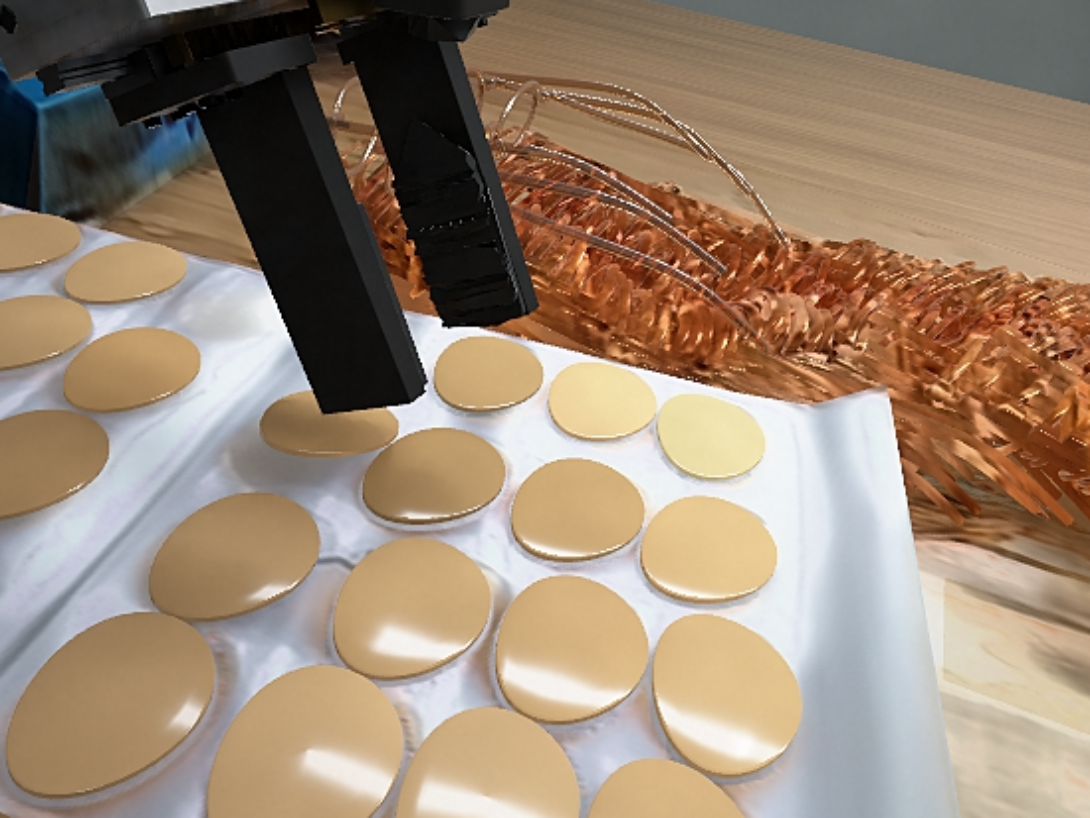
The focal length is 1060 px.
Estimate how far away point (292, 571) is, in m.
0.266
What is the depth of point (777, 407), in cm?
38.4
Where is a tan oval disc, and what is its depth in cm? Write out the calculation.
Location: (117, 700)
Edge pixels: (24, 791), (190, 625)
Apparent size = sqrt((190 - 24)^2 + (791 - 625)^2) = 235 px
Real size: about 4.8 cm
Distance from the camera = focal length * real size / apparent size = 1060 * 4.8 / 235 = 21.7 cm
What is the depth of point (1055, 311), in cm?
49.9
